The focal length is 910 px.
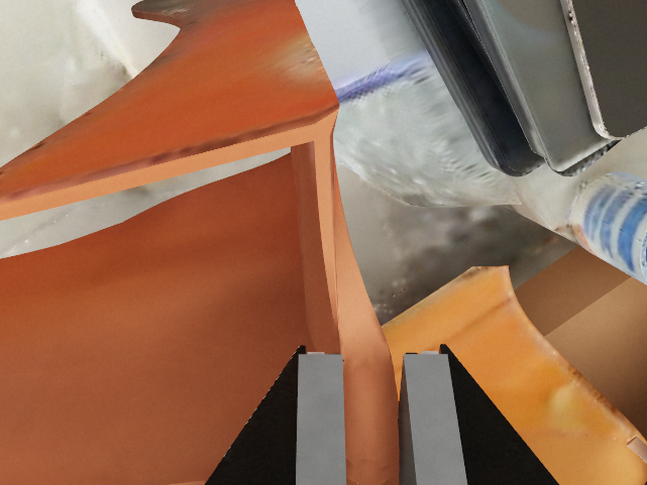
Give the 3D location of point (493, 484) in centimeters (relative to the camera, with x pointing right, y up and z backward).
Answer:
(2.0, -2.9, -10.9)

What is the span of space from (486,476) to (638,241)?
14.14 inches

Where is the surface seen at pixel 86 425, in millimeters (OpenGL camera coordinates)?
(-44, -34, -171)

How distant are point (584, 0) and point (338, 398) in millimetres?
280

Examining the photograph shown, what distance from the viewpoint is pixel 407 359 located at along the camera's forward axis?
124mm

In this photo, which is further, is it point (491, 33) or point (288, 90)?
point (491, 33)

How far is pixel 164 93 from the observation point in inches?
6.69

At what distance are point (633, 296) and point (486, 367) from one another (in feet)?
0.881

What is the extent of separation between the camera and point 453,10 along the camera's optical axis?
0.417 m

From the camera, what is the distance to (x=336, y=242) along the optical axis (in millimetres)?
137

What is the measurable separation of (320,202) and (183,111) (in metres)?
0.034

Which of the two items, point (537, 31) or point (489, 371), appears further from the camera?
point (489, 371)

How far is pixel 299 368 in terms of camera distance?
12.3cm

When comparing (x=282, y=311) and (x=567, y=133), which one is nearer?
(x=282, y=311)

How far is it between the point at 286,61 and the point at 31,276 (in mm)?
127

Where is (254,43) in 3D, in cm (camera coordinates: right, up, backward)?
(-1.4, 4.2, -19.2)

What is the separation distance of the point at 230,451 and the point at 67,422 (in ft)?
0.233

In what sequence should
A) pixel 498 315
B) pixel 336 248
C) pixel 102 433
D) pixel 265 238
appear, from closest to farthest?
pixel 336 248 → pixel 102 433 → pixel 265 238 → pixel 498 315

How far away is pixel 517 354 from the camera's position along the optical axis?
450mm

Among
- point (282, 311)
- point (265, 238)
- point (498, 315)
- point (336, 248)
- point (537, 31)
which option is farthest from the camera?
point (498, 315)

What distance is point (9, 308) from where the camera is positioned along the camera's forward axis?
0.237 meters

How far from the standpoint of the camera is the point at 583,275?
0.693 metres

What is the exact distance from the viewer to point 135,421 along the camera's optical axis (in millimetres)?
169
